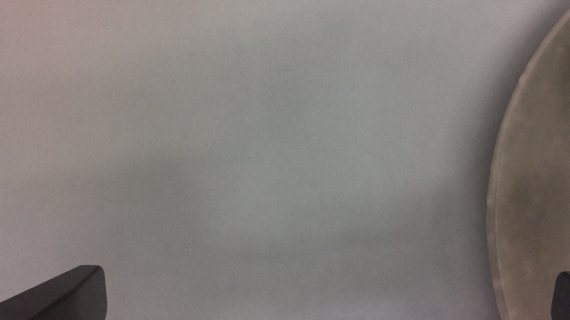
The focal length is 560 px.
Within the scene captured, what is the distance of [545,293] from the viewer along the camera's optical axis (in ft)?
0.640

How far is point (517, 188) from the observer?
0.196 m

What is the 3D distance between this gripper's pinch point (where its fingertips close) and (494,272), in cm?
8.8

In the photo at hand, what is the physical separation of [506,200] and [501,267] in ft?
0.077

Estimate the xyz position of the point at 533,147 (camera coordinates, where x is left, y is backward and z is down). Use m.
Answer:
(-0.088, -0.199, -0.005)

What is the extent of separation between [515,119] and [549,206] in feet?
0.121

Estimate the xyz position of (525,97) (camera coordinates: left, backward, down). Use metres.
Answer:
(-0.081, -0.189, -0.021)

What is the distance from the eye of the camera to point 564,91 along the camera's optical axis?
0.660ft

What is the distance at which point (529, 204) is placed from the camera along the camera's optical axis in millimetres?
198

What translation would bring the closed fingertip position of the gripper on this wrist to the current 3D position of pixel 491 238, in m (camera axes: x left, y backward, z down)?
(-0.056, -0.068, -0.001)

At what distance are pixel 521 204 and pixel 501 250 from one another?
21mm

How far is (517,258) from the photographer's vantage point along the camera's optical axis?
193 mm

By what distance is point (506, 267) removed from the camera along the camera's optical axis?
18.7 centimetres

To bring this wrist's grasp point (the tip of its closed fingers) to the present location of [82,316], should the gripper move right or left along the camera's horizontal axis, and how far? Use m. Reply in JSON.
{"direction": "left", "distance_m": 0.043}

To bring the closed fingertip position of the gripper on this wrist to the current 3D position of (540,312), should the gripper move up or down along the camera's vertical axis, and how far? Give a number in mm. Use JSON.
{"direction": "down", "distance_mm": 26}

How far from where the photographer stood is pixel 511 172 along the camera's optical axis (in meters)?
0.193

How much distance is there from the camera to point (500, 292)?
0.174 meters

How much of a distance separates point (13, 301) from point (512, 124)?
0.157 meters

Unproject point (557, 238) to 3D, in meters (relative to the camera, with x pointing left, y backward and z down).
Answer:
(-0.096, -0.198, 0.028)

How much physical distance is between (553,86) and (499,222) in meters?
0.054

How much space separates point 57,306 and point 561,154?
179 mm

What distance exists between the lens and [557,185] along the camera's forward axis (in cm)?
20.1
